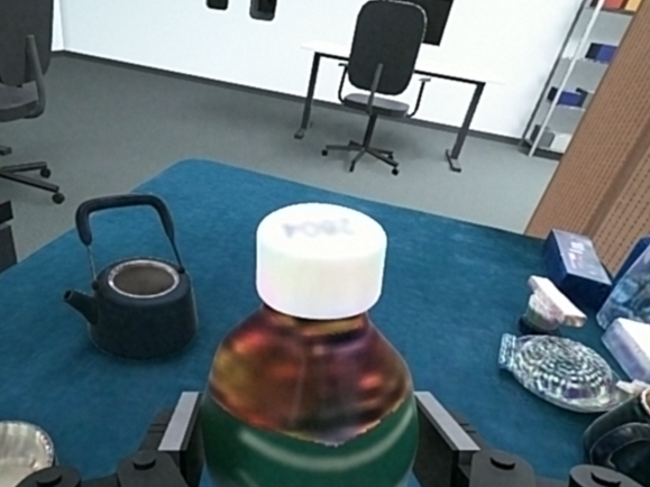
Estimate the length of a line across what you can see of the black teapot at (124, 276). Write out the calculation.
Actual span ≈ 14.5 cm
Edges: (111, 195), (138, 360)
Apparent span = √((138 − 111)² + (360 − 195)²) = 167 px
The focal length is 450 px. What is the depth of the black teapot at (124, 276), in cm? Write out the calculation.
Distance from the camera = focal length × actual span ÷ apparent span = 450 × 14.5 ÷ 167 = 39.1 cm
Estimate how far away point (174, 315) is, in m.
0.38
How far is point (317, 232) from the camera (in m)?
0.10
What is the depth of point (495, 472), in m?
0.10
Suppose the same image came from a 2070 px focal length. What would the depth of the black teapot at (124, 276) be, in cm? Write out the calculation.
Distance from the camera = focal length × actual span ÷ apparent span = 2070 × 14.5 ÷ 167 = 179.7 cm
